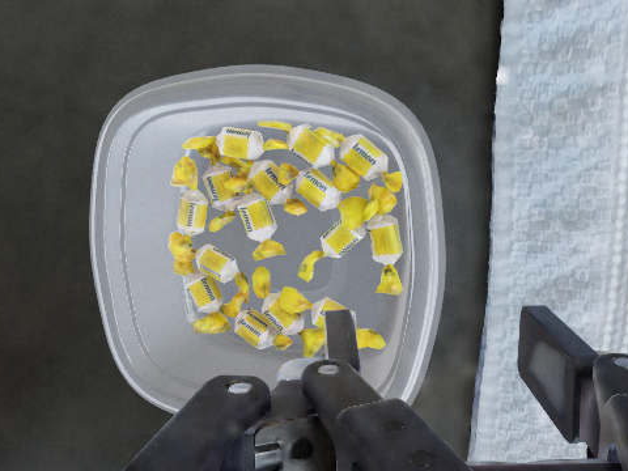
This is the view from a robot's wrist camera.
| depth to pixel (592,87) | 0.246 metres. |
| depth to the sweet at pixel (329,198) | 0.284 metres. |
| pixel (580,77) z distance from camera | 0.246 metres. |
| pixel (247,32) distance to camera | 0.294 metres. |
| pixel (242,138) depth (from camera) | 0.292 metres. |
| pixel (302,15) z-depth | 0.284 metres. |
| distance between pixel (247,32) and the sweet at pixel (329,198) | 0.097 metres. |
